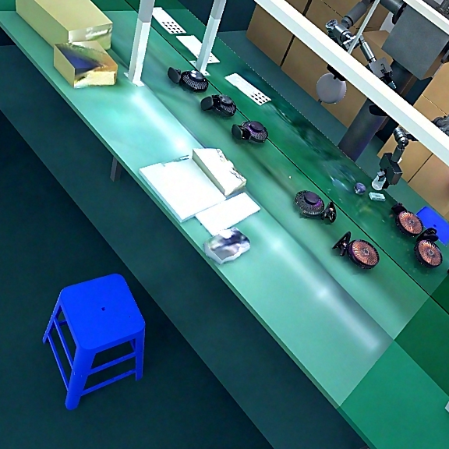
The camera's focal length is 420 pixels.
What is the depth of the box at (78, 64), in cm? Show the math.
True size: about 27.0 cm
Edge pixels: (54, 66), (114, 62)
Size in the image = sqrt((114 - 54)^2 + (66 - 62)^2) = 60 px
Depth = focal length * true size / size in the image = 420 * 27.0 / 60 = 189.0 cm
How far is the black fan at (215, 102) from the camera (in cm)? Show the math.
True size: about 19.0 cm
Edge pixels: (202, 99), (236, 109)
Size in the image = sqrt((236 - 202)^2 + (109 - 99)^2) = 35 px
Depth = focal length * true size / size in the image = 420 * 19.0 / 35 = 228.0 cm
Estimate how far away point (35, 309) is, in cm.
197.9
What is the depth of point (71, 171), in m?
2.565
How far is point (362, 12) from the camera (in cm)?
227.4
